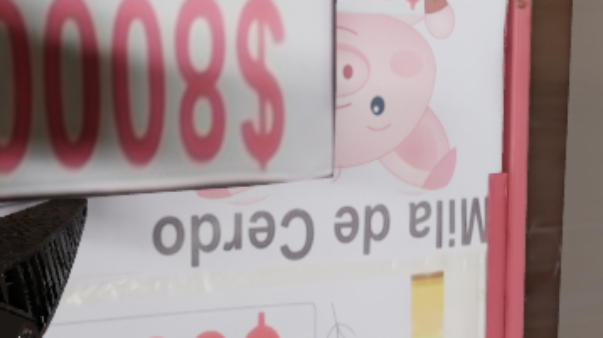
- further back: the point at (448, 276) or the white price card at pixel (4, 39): the point at (448, 276)
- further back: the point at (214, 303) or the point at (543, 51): the point at (543, 51)
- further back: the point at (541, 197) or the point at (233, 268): the point at (541, 197)
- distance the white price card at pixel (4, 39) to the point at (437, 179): 24.4 cm
